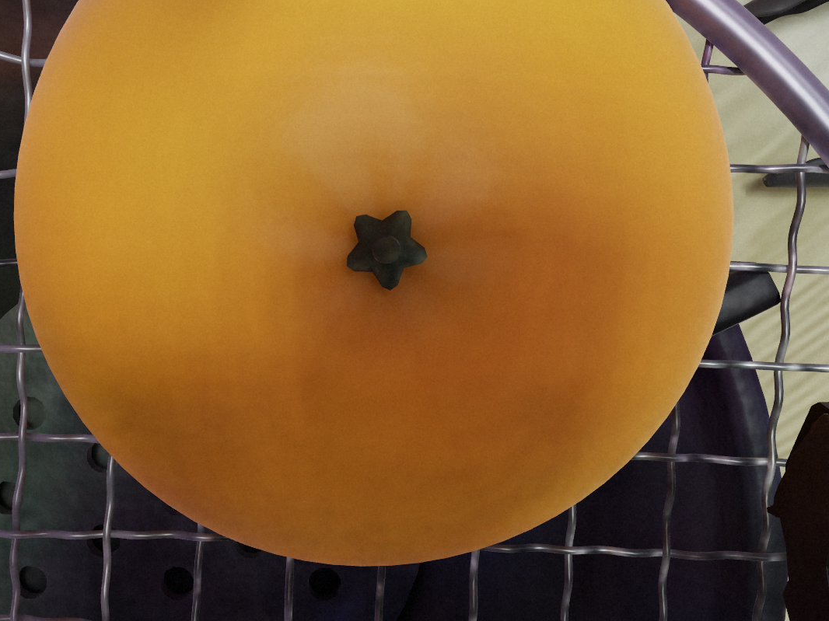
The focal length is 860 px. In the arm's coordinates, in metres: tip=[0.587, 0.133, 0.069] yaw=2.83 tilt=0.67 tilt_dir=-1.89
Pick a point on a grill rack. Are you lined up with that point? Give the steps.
Grill rack: pixel (768, 60)
Spot straight below the gripper: (347, 410)
Error right in the picture ≈ 0.057 m
Error up in the picture ≈ 0.048 m
Picture right, in the arm's axes = (cos(yaw), sin(yaw)) = (cos(2.83), sin(2.83)) = (-0.952, 0.307)
Picture up, in the arm's axes = (-sin(yaw), cos(yaw)) = (-0.307, -0.952)
Move = error right × picture right + error up × picture up = 0.057 × (-0.952, 0.307) + 0.048 × (-0.307, -0.952) = (-0.069, -0.028) m
New position = tip + move = (0.587, 0.133) + (-0.069, -0.028) = (0.518, 0.105) m
Distance to move = √((-0.069)² + (-0.028)²) = 0.074 m
Lined up (within 0.02 m)? 0.074 ≥ 0.02, so no
